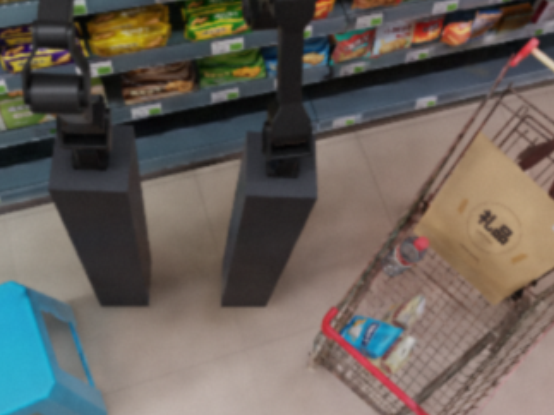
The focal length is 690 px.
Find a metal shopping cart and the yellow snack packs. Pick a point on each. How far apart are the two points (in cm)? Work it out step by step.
Metal shopping cart: pixel (505, 323), depth ≈ 187.8 cm
Yellow snack packs: pixel (108, 38), depth ≈ 163.1 cm
Difference in the image plane ≈ 123.0 cm
Depth difference = 187.8 - 163.1 = 24.7 cm
Distance = √(difference in the image plane² + depth difference²) = √(123.0² + 24.7²) = 125.5 cm
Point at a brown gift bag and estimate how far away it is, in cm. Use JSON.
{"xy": [494, 199], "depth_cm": 172.2}
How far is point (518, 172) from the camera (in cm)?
168.5
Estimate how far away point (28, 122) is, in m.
1.81
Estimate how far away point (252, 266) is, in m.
1.78
